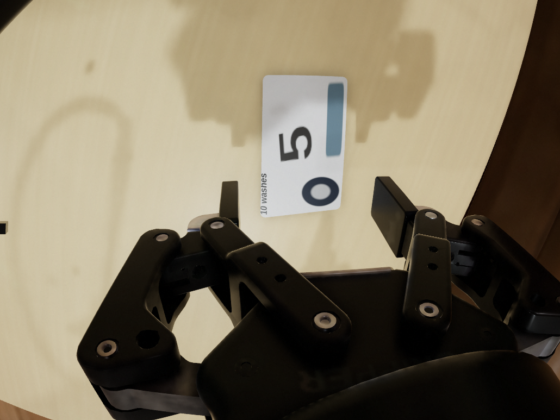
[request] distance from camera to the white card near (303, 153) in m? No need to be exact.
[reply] 0.21 m.
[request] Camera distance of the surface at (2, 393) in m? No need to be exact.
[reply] 0.27 m.
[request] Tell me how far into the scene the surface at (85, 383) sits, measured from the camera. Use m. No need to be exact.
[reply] 0.27 m.
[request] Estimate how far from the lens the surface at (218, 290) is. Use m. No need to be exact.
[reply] 0.12 m.
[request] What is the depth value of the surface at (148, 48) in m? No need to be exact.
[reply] 0.18 m.
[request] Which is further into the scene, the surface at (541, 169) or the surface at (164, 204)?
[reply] The surface at (541, 169).
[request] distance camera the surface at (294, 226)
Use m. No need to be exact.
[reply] 0.23 m.
